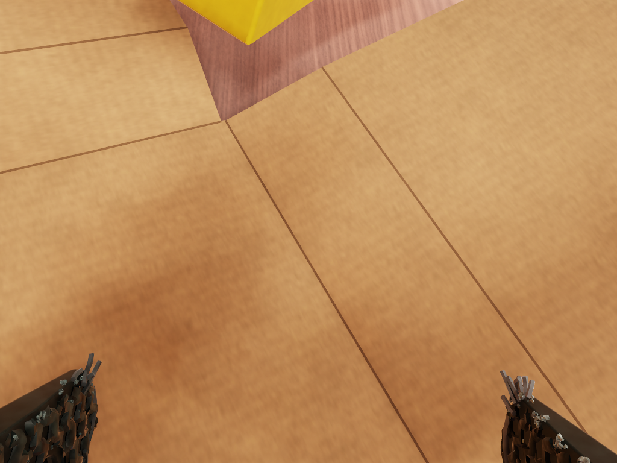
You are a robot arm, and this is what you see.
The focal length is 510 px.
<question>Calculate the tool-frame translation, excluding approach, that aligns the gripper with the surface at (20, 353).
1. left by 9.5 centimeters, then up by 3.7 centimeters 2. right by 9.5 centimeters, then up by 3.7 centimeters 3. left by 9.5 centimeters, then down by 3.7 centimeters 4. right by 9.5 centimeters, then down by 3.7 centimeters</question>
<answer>3.</answer>
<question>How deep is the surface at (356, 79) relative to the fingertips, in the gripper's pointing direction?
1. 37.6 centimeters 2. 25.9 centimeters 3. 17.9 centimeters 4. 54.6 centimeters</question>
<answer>3.</answer>
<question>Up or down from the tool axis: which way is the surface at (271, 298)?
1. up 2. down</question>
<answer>2.</answer>
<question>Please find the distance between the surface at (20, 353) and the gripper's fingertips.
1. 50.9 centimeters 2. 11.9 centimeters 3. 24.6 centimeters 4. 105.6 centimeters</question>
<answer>2.</answer>
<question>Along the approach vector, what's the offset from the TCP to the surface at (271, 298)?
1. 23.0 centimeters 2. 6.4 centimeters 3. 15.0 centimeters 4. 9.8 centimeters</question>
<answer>4.</answer>
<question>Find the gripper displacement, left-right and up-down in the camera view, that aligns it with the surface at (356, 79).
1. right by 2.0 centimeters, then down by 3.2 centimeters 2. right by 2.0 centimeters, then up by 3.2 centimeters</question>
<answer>2.</answer>
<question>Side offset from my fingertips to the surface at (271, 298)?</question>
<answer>left by 1.5 centimeters</answer>
